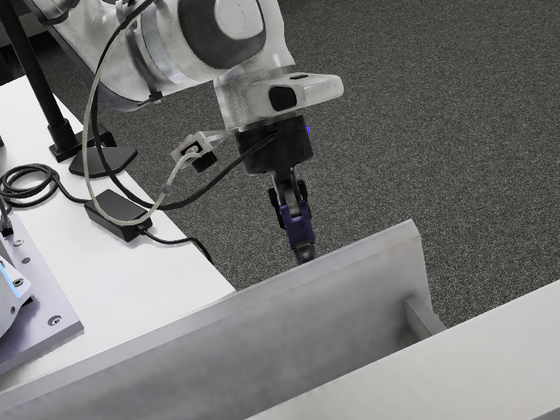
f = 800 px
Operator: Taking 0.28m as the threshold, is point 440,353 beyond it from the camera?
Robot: Yes.
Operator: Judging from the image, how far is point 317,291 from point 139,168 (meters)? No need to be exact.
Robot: 2.0m.
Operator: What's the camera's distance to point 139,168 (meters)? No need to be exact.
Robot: 2.7m.
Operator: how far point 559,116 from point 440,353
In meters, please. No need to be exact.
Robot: 2.0m.
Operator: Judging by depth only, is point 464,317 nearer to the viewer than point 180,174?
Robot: Yes.
